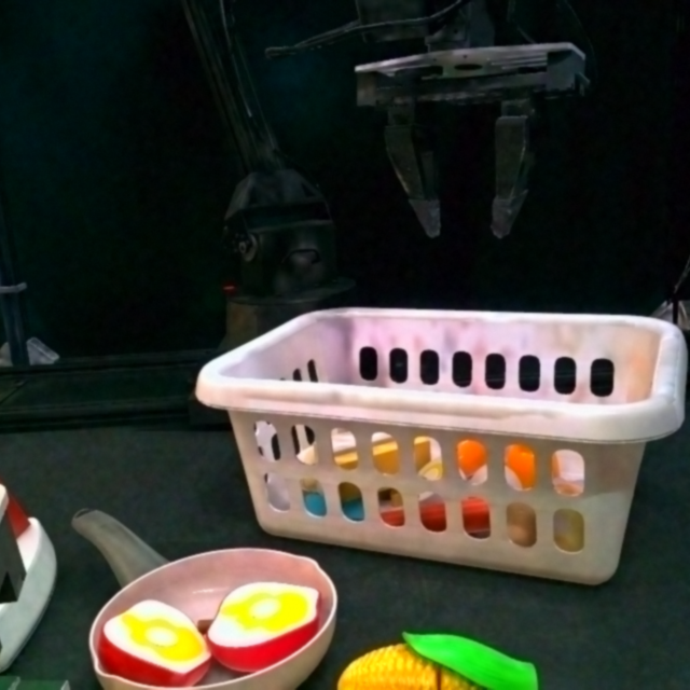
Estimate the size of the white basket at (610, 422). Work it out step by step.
Real size ≈ 23.0 cm
Opposite edges: (236, 438), (644, 450)
Apparent size = √((644 − 236)² + (450 − 438)²) = 408 px
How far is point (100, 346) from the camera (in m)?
0.911
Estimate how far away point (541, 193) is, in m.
0.868
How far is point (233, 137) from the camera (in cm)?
74.0
